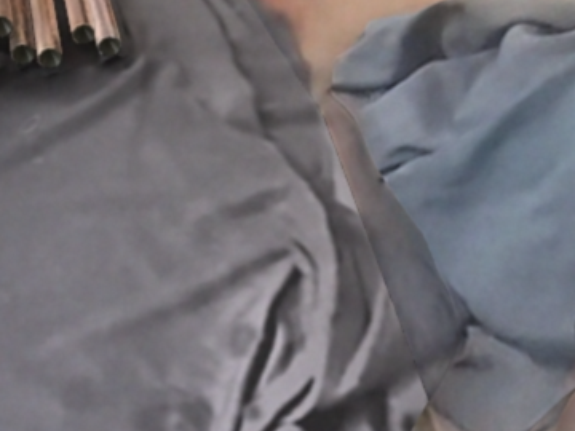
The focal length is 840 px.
Measured from the camera, the blue grey rag near (537, 110) is 35.0 cm away.
Behind the point at (53, 390), at a greater camera distance, sits the point at (233, 260), by 5.0 cm.
The point at (446, 197) sits 34.4 cm from the camera.
